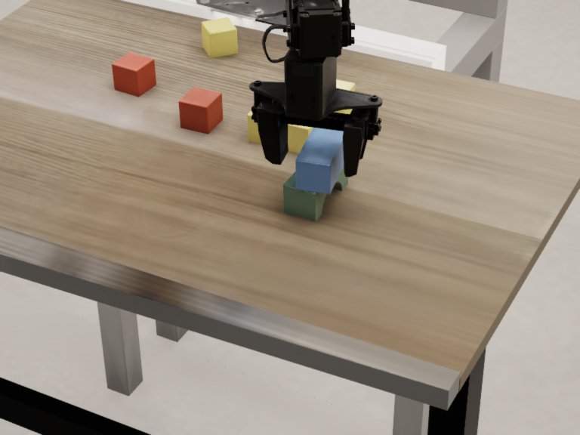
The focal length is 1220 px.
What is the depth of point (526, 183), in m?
1.019
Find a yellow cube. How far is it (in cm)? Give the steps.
Location: (213, 38)
Edges: (216, 19), (222, 56)
Size in the image = sqrt((222 - 216)^2 + (56 - 19)^2) = 37 px
True size: about 3.8 cm
Distance = focal length * true size / size in the image = 1220 * 3.8 / 37 = 125.3 cm
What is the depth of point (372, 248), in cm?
94.8
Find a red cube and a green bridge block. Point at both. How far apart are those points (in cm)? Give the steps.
Red cube: pixel (199, 112), depth: about 108.1 cm
Green bridge block: pixel (298, 200), depth: about 97.4 cm
Difference across the image: about 11.8 cm
Depth difference = 108.1 - 97.4 = 10.7 cm
Straight-line distance = sqrt(difference across the image^2 + depth difference^2) = sqrt(11.8^2 + 10.7^2) = 15.9 cm
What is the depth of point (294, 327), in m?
0.863
